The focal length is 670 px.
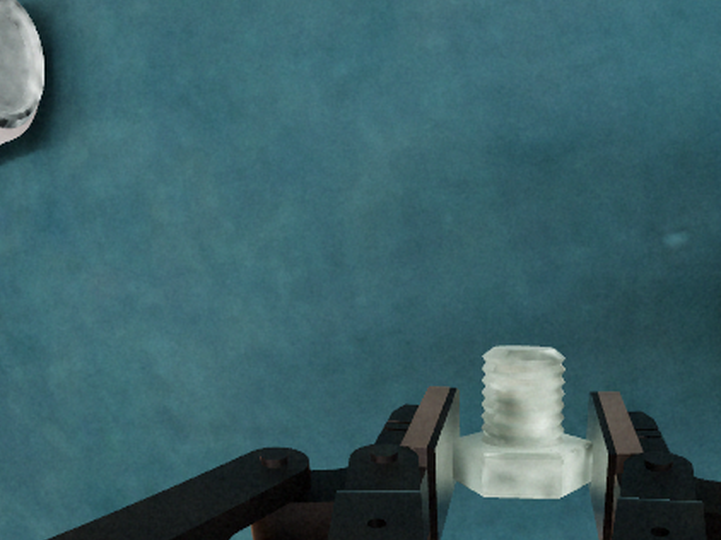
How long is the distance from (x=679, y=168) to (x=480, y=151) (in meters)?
0.072

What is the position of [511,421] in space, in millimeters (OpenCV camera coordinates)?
(30, 32, 134)

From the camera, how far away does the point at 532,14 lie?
8.53 inches

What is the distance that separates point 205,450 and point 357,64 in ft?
0.556

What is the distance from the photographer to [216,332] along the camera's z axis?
265 millimetres

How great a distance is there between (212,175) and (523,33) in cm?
12.8

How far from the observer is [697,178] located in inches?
8.46

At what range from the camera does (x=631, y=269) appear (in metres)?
0.227

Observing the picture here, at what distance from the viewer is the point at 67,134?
26.5 centimetres

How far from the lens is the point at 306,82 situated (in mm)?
238

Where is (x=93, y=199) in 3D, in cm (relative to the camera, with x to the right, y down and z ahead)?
(-11.4, -2.5, 26.7)

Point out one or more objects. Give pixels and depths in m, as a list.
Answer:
- bolt (489, 467): 0.130 m

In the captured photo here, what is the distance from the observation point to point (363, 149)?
23.9cm

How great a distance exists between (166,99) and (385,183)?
0.308 feet

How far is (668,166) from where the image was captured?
0.710 ft
